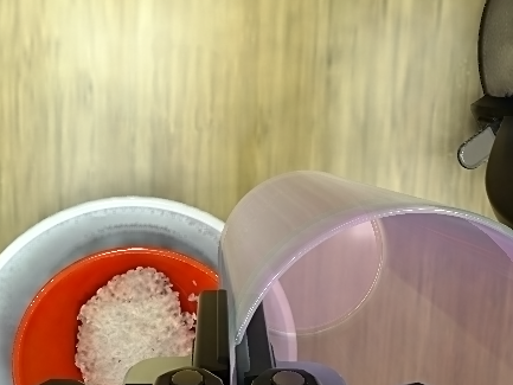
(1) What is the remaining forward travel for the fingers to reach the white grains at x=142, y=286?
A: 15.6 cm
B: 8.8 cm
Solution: A
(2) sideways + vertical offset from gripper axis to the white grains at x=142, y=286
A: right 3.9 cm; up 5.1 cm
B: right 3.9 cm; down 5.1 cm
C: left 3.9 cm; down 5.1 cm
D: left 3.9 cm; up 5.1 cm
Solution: C
